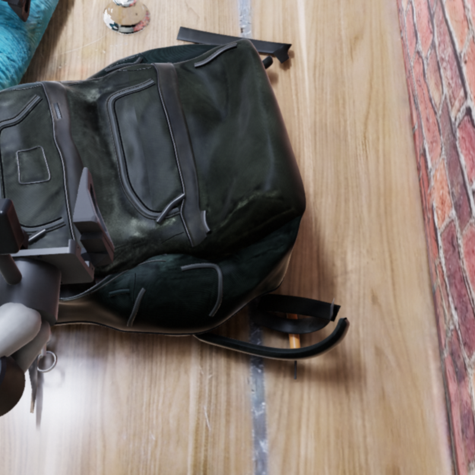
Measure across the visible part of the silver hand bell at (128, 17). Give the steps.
Physical size: about 7.7 cm
Edge pixels: (102, 17), (150, 17)
Size in pixels = 150 - 102 = 48 px
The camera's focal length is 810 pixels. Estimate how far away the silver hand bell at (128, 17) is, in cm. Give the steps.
Depth = focal length * physical size / size in pixels = 810 * 7.7 / 48 = 129.9 cm
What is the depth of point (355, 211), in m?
1.235
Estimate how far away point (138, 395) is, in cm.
106.2
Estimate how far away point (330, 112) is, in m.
1.312
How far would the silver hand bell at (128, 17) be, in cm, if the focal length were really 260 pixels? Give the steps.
Depth = focal length * physical size / size in pixels = 260 * 7.7 / 48 = 41.7 cm
